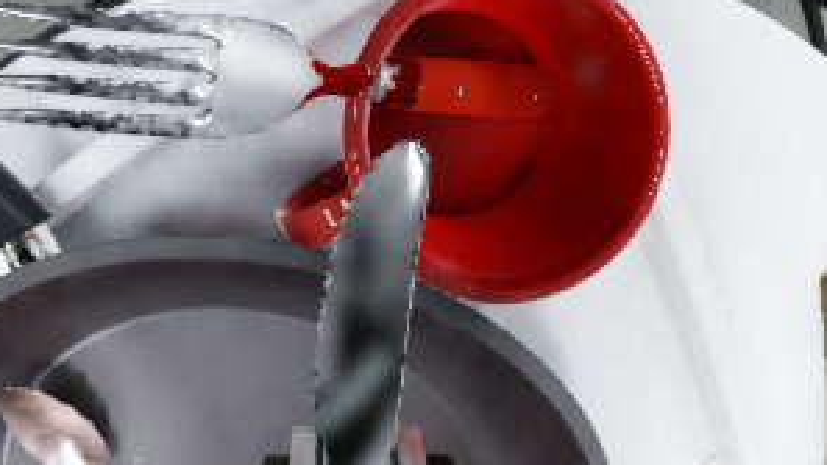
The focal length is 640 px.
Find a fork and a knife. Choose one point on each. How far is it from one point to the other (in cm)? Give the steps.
Fork: at (243, 79), depth ≈ 12.2 cm
Knife: at (355, 366), depth ≈ 10.7 cm
Difference in the image plane ≈ 5.6 cm
Depth difference = 12.2 − 10.7 = 1.5 cm
Straight-line distance = √(difference in the image plane² + depth difference²) = √(5.6² + 1.5²) = 5.8 cm
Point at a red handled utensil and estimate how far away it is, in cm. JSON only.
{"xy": [23, 407], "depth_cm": 22.5}
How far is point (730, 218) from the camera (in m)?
0.25
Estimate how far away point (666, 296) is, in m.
0.25
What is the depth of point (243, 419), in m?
0.25
